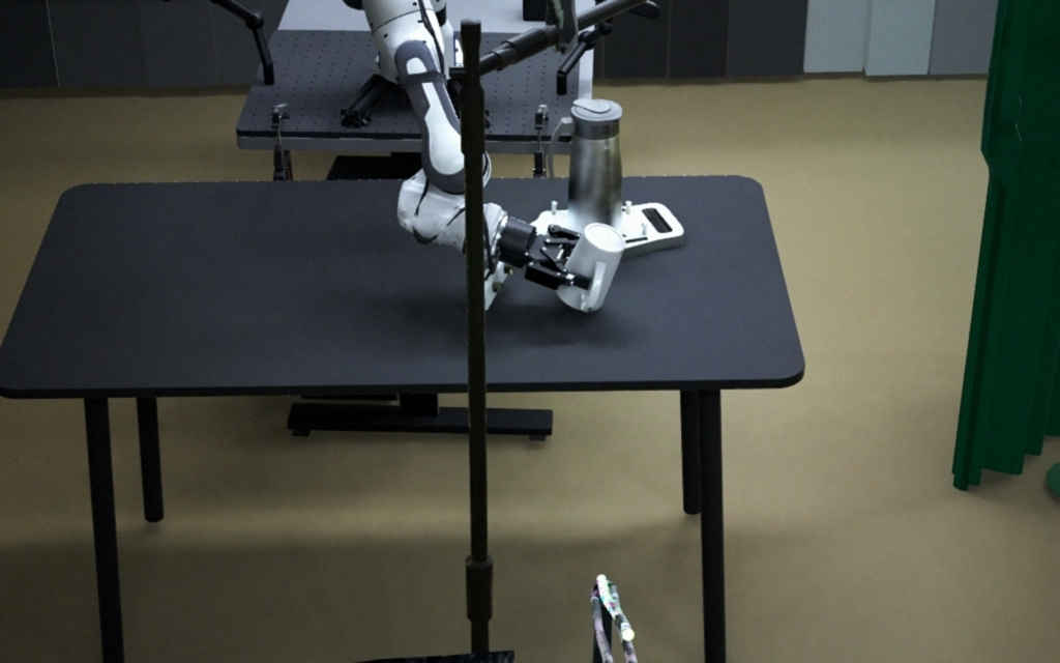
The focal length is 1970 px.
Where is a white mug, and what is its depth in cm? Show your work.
Pixel: (596, 255)
Opposite edges: (574, 307), (607, 225)
Apparent size = sqrt((607 - 574)^2 + (307 - 225)^2) = 88 px
Real size ≈ 14.4 cm
Depth = focal length * real size / apparent size = 1970 * 14.4 / 88 = 322.4 cm
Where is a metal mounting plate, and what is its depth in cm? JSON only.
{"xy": [632, 224], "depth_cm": 348.4}
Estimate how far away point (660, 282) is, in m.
3.352
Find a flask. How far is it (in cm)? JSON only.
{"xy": [593, 206], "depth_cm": 338.6}
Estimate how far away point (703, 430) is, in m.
3.277
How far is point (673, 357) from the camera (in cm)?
315.0
